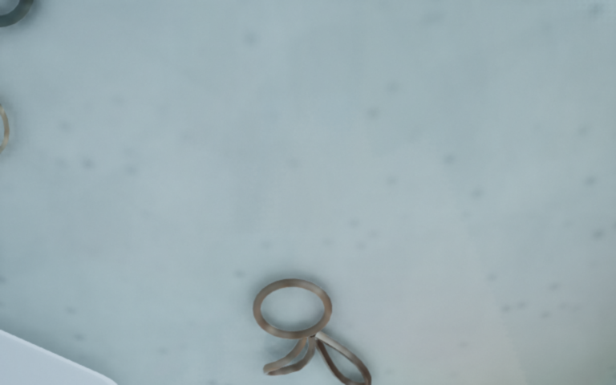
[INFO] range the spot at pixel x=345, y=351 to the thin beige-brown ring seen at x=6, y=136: 0.095 m
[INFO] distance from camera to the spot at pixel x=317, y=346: 0.148 m
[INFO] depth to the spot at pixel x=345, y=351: 0.149 m
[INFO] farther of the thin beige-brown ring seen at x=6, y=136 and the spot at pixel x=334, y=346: the spot at pixel x=334, y=346
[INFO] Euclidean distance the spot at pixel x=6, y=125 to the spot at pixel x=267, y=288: 0.067 m
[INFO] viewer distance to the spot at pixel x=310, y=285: 0.137 m
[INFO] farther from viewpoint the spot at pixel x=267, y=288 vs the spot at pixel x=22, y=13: the spot at pixel x=267, y=288
